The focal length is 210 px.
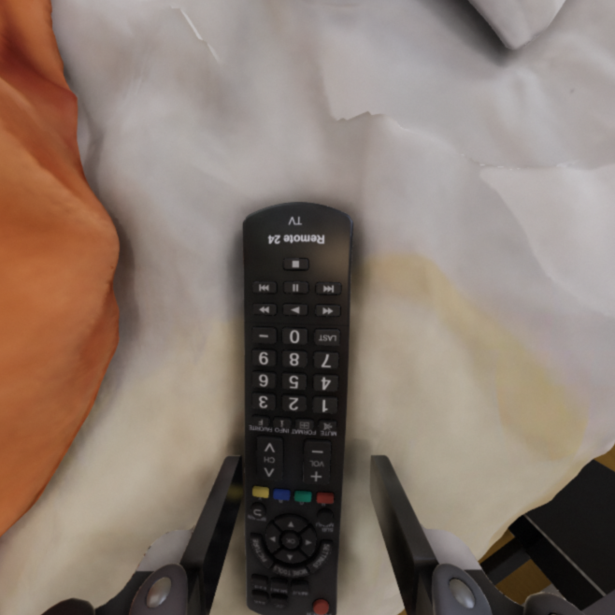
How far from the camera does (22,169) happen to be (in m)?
0.06

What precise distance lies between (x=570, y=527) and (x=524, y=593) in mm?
1450

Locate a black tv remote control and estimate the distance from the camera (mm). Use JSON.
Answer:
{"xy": [280, 568], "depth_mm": 112}

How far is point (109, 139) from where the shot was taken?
88 millimetres

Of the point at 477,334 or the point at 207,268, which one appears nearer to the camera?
the point at 207,268

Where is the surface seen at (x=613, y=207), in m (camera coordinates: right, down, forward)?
(0.160, -0.053, 0.117)

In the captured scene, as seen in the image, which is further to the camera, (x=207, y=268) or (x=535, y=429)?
(x=535, y=429)

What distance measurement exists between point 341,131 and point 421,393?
0.13m

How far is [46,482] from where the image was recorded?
9.1 cm

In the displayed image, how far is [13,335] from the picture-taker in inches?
2.46

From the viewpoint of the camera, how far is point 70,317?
71 mm

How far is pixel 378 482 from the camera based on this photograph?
9.2 cm

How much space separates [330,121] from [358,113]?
0.046 feet

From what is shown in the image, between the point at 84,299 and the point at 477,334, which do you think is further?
the point at 477,334

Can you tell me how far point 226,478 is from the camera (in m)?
0.09

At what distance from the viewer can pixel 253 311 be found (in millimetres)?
96

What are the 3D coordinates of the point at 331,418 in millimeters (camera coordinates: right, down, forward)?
(10, 51, 103)

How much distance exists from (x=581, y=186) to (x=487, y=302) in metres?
0.07
